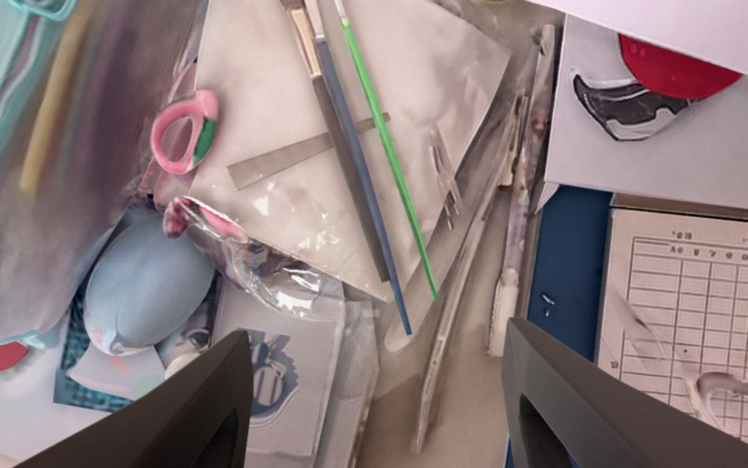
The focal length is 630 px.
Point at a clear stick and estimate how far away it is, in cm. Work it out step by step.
Location: (497, 171)
Edges: (417, 438), (506, 123)
Size in the image = √((506 - 417)² + (438 - 123)²) = 327 px
Physical size ≈ 15.7 cm
Depth = focal length · physical size / size in the image = 630 · 15.7 / 327 = 30.2 cm
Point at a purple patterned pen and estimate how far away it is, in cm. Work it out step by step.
Location: (516, 227)
Edges: (496, 357), (552, 25)
Size in the image = √((552 - 496)² + (357 - 25)²) = 337 px
Physical size ≈ 16.1 cm
Depth = focal length · physical size / size in the image = 630 · 16.1 / 337 = 30.1 cm
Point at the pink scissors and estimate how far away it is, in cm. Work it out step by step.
Location: (203, 133)
Edges: (175, 173), (189, 93)
Size in the image = √((189 - 175)² + (173 - 93)²) = 81 px
Physical size ≈ 3.3 cm
Depth = focal length · physical size / size in the image = 630 · 3.3 / 81 = 25.7 cm
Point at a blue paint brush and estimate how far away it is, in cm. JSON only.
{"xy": [318, 30], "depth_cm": 26.4}
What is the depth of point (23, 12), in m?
0.222
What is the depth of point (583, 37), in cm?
30.3
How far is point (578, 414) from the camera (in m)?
0.081
